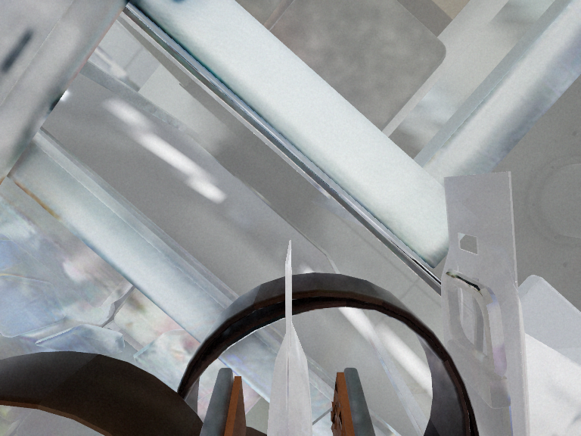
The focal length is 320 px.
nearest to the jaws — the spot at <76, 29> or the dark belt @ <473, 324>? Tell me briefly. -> The dark belt @ <473, 324> is the closer one.
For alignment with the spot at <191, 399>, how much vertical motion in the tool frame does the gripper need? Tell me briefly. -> A correction of 5.6 centimeters down.
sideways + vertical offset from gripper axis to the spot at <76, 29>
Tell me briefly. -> Shift 9.2 centimeters left and 10.7 centimeters up.
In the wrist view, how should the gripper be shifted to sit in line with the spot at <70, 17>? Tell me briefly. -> Go 9.0 centimeters left and 11.1 centimeters up.
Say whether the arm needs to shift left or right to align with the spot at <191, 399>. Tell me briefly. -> From what I can see, left.
